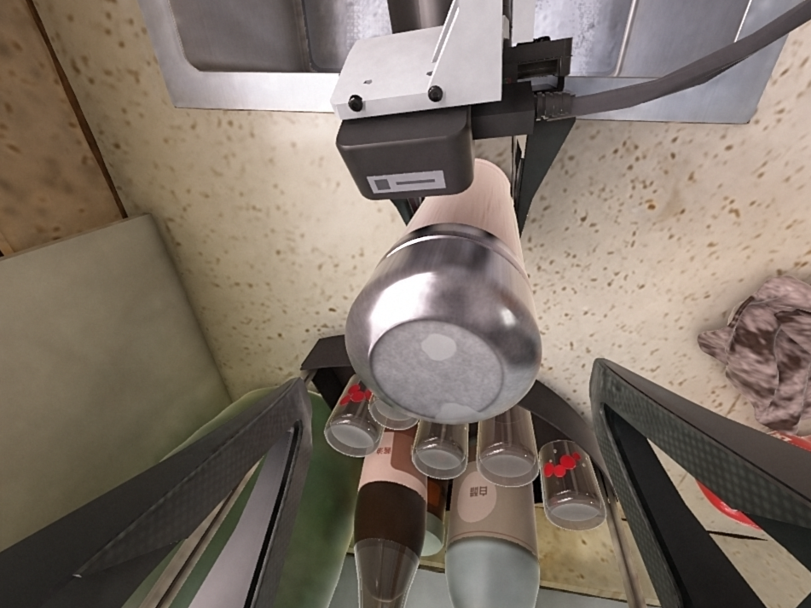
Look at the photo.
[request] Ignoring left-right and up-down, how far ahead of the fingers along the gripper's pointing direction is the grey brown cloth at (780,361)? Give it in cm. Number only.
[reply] 13.4
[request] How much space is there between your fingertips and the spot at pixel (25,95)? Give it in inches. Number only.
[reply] 14.5
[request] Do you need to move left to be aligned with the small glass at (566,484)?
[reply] No.
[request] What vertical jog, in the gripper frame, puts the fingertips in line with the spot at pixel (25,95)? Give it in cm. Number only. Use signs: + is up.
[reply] 8.4
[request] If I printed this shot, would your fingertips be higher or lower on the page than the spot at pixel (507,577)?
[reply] Higher.
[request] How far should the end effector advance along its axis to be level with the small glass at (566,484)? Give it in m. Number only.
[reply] 0.119
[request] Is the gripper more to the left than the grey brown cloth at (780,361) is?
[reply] Yes.
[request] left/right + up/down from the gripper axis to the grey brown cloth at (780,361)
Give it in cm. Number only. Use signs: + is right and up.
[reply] (28.4, -11.0)
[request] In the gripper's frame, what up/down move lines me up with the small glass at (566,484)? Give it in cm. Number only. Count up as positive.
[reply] -24.7
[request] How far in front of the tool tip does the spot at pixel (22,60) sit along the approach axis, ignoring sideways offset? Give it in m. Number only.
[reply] 0.212
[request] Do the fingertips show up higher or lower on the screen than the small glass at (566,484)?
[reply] Higher.
